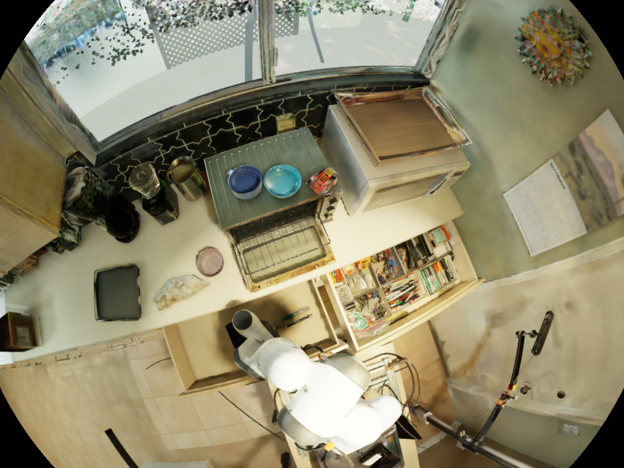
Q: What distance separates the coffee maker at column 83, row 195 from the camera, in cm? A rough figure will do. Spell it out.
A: Fifty-five centimetres.
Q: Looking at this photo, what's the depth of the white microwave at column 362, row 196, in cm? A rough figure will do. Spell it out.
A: Eighty-two centimetres.
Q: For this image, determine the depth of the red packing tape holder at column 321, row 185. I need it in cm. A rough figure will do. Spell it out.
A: Seventy-five centimetres.
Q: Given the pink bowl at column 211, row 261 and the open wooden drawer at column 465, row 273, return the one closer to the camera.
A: The pink bowl.
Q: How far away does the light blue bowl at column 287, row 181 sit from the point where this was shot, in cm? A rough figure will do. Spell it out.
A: Seventy-seven centimetres.
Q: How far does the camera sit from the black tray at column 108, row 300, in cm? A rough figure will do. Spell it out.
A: Eighty-one centimetres.
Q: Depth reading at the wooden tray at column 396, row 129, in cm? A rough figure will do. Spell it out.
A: Eighty-four centimetres.
